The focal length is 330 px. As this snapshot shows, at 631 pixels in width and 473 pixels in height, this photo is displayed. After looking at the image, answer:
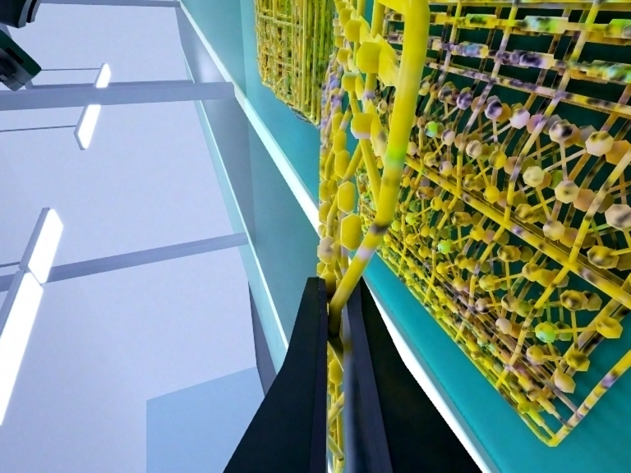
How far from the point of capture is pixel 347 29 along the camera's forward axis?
0.091 m

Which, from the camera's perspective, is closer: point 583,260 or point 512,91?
point 583,260

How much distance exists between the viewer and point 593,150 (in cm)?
12.7

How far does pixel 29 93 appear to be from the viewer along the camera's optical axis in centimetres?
81.7

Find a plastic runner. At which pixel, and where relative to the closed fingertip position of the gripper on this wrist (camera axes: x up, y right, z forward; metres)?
(308, 66), offset (0.187, -0.013, 0.228)

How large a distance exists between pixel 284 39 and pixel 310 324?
13.69 inches

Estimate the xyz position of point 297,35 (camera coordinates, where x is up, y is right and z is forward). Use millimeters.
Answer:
(203, -18, 335)

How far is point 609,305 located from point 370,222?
7.61 inches

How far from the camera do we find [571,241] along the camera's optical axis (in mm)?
147

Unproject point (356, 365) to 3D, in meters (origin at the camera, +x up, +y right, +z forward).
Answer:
(-0.025, 0.008, 0.064)

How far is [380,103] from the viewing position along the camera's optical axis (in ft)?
0.807

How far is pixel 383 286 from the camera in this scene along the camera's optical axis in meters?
0.357

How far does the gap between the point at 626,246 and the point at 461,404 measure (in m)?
0.183

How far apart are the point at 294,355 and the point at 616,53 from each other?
0.570 feet

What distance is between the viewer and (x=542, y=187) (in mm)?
152

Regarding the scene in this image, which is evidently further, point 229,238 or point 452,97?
point 229,238

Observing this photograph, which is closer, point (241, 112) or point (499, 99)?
point (499, 99)

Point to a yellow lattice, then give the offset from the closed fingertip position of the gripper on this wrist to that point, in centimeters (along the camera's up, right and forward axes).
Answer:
(275, 35), offset (23.4, -4.8, 25.6)

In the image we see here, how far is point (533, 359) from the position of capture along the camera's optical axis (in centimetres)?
16.9
